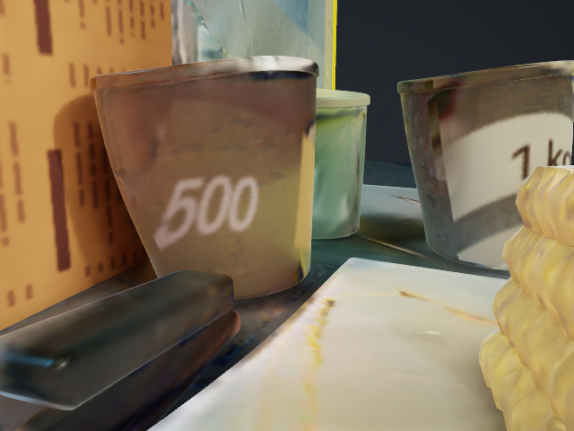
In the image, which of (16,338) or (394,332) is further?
(394,332)

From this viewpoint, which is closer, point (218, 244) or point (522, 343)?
point (522, 343)

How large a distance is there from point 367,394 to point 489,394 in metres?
0.041

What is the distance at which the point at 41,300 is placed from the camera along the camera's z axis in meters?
0.274

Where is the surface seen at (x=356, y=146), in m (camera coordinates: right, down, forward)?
(0.051, -0.050, 0.380)

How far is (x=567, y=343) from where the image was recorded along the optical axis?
0.128m

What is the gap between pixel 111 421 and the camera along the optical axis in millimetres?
163

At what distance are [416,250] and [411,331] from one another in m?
0.162

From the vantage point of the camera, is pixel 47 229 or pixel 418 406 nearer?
pixel 418 406

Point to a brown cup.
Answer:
(238, 163)

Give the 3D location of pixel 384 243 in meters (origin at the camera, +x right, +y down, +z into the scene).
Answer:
(0.074, 0.021, 0.392)

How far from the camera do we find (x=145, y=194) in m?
0.262

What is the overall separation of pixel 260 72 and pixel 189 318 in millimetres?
132

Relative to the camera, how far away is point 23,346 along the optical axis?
144mm

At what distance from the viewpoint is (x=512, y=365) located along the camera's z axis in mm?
162

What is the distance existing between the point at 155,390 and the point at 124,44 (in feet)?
0.741

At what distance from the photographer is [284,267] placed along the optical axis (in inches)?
11.55

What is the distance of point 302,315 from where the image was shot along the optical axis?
0.238m
